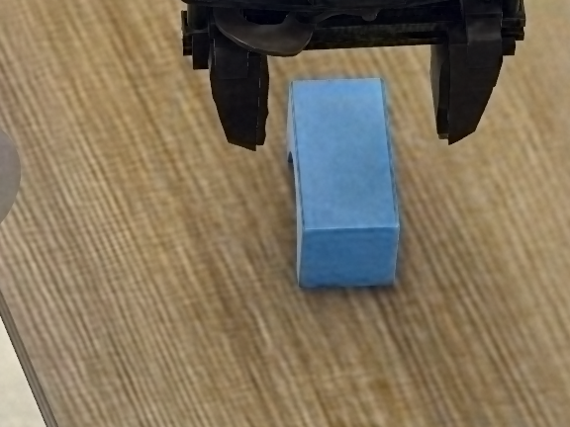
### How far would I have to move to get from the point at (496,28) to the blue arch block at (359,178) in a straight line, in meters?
0.081 meters.

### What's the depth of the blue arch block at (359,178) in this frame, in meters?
1.169 meters.

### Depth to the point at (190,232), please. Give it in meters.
1.193 meters.

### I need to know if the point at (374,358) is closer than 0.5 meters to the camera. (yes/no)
No.

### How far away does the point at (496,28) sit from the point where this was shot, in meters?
1.113 meters.

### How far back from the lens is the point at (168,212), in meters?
1.198 meters.

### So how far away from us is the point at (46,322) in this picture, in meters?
1.170 meters.

